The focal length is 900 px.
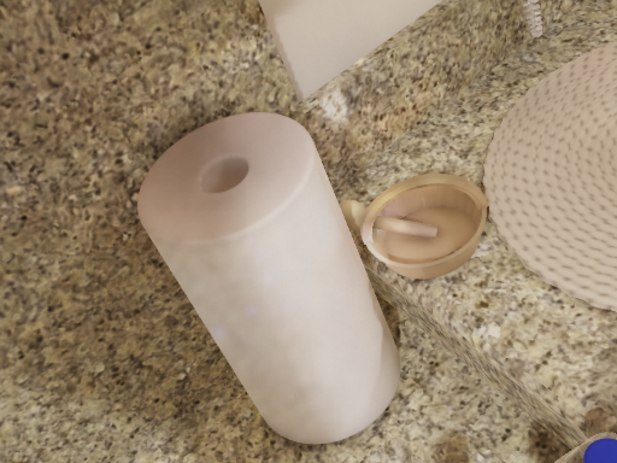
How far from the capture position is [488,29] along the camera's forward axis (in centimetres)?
93.9

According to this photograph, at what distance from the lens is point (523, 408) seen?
31.54 inches

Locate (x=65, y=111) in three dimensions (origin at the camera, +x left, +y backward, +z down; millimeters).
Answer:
(192, -709, -95)

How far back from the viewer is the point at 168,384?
0.905 m

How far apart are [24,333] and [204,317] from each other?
163mm

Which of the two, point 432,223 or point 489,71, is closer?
point 432,223

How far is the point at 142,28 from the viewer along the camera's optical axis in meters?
0.715

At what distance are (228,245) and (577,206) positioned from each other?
1.071ft

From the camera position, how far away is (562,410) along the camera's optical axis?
67.8cm

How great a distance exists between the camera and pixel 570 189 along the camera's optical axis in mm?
807

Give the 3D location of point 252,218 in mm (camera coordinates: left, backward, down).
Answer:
(41, -658, -9)

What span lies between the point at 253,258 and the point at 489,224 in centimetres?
25.3

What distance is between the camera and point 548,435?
782 millimetres

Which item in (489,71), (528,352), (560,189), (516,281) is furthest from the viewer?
(489,71)

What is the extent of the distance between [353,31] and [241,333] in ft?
1.049

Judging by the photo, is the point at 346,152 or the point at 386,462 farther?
the point at 346,152

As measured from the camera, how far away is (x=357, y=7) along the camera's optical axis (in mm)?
853
